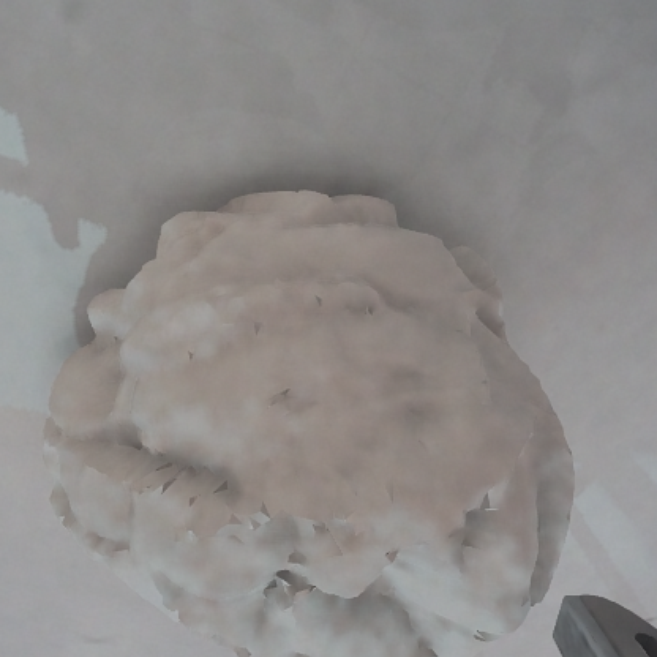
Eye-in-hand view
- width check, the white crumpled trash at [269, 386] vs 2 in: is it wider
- yep
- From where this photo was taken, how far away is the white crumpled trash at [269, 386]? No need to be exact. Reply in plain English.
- The depth at the white crumpled trash at [269, 386] is 3 in.
